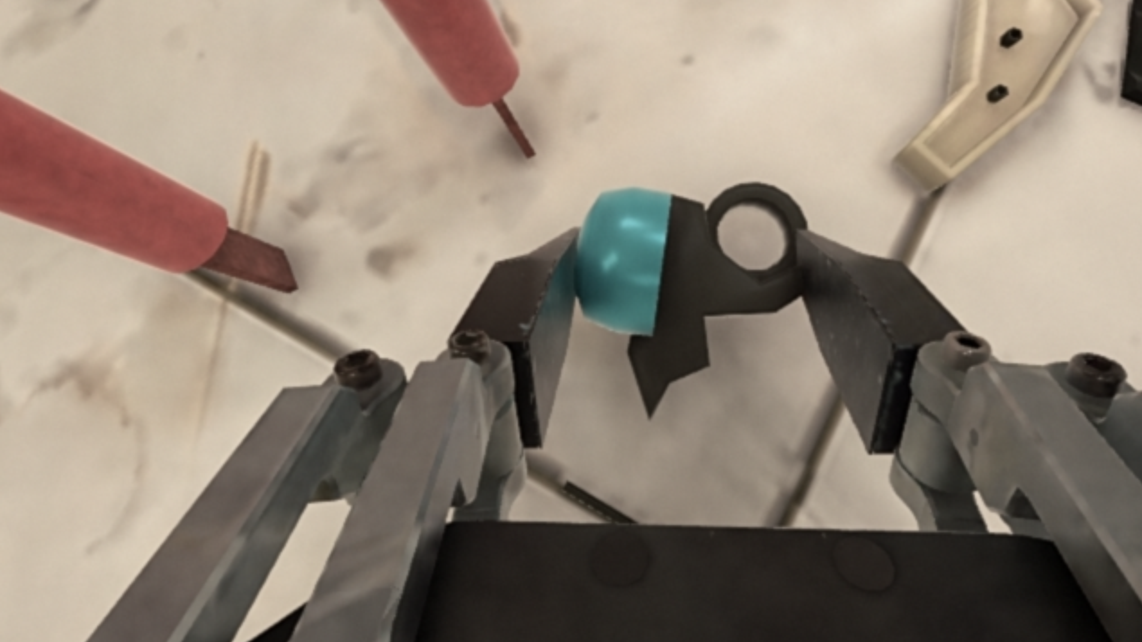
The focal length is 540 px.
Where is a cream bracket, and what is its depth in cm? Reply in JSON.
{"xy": [1024, 4], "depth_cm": 16.9}
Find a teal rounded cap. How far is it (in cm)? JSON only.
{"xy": [646, 256], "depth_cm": 10.4}
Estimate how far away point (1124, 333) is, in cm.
15.8
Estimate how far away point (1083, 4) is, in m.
0.164
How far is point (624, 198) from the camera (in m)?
0.110
